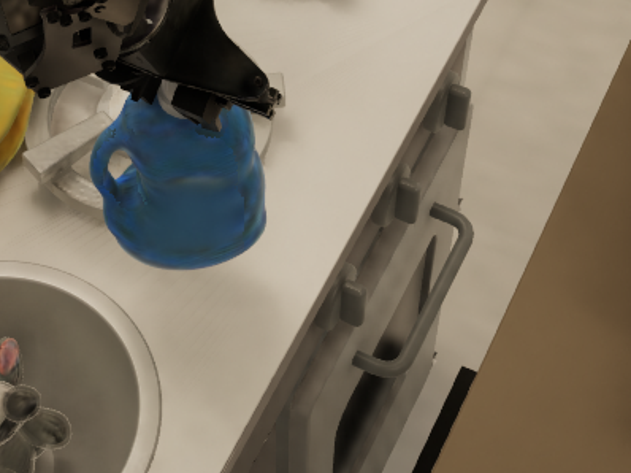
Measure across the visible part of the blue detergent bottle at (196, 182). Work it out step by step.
Actual size: about 7.5 cm
Edge pixels: (91, 182), (264, 182)
Apparent size = 264 - 91 = 173 px
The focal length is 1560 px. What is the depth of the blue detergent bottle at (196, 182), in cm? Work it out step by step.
Distance = focal length * actual size / apparent size = 1560 * 7.5 / 173 = 67.6 cm
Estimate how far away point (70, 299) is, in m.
0.74
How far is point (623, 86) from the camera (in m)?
0.69
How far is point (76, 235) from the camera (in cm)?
76.7
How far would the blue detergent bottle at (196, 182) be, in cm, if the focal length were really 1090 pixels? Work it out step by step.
Distance = focal length * actual size / apparent size = 1090 * 7.5 / 173 = 47.3 cm
